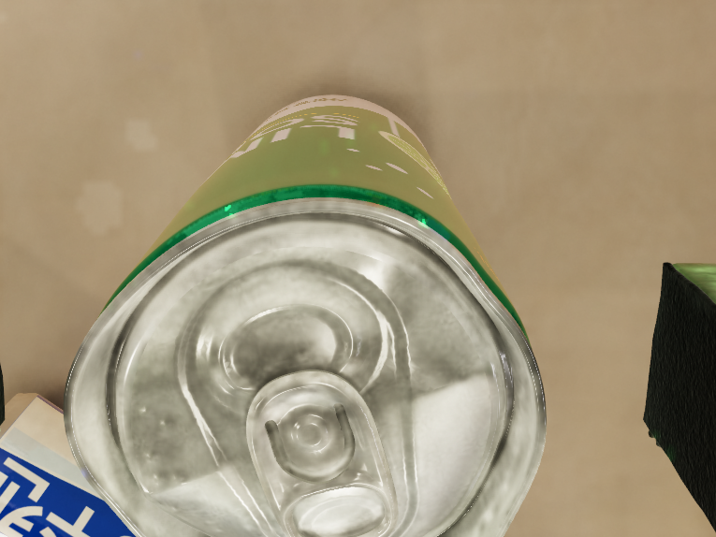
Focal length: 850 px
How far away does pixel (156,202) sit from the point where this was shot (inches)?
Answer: 8.8 in, roughly.
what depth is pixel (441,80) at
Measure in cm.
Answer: It's about 21.4 cm away.
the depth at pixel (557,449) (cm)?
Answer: Its depth is about 24.3 cm.
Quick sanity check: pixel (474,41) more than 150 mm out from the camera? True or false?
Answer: true
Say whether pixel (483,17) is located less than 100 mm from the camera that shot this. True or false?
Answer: false
